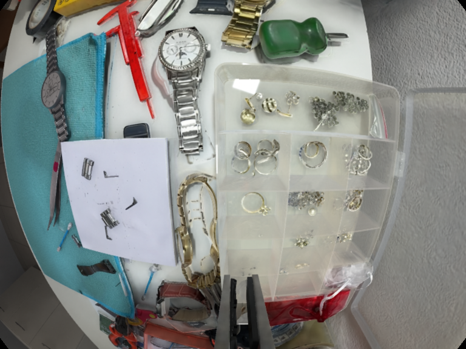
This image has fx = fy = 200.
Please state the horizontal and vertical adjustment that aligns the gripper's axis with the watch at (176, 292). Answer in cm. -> 6.3 to the left / 6.1 down
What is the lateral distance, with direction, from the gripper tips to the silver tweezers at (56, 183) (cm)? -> 18.9 to the left
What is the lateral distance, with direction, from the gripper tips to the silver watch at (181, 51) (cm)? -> 4.2 to the left
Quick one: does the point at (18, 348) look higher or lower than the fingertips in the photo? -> lower
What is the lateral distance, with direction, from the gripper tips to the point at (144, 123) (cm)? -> 7.6 to the left
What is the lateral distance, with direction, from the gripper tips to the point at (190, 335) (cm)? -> 6.8 to the left
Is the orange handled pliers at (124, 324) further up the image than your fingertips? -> no
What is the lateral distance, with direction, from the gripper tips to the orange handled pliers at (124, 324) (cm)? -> 17.0 to the left
